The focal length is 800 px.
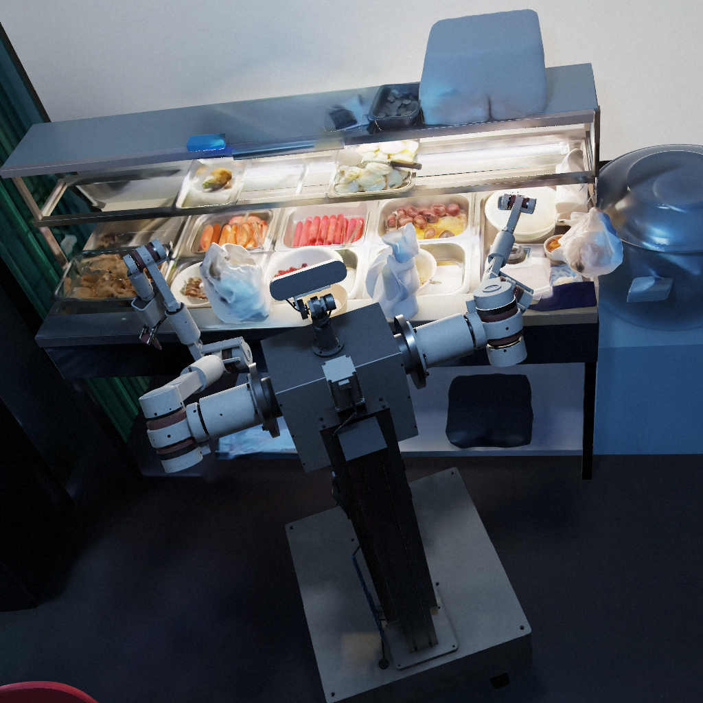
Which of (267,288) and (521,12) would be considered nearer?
(521,12)

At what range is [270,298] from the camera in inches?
97.02

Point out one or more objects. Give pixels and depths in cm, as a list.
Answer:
- white draped form [395,273]: 222.7 cm

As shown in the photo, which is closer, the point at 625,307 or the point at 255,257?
the point at 625,307

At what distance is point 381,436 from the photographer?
4.909 ft

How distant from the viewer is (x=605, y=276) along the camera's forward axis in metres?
2.477

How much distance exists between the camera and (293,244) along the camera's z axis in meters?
2.766

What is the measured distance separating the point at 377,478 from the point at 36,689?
0.969 meters

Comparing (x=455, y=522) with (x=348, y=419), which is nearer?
(x=348, y=419)

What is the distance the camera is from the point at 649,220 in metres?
2.263

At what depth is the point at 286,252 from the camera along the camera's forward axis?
2.643 metres

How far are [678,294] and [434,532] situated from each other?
99.1 centimetres

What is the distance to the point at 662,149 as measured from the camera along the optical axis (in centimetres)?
246.4

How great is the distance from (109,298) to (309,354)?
1165 millimetres

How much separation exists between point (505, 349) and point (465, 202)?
1114 millimetres

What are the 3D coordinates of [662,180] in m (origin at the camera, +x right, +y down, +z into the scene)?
(0.898, -0.492, 2.320)

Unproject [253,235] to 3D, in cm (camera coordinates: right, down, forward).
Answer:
(-34.0, -40.2, 279.7)

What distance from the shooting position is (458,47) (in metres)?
2.038
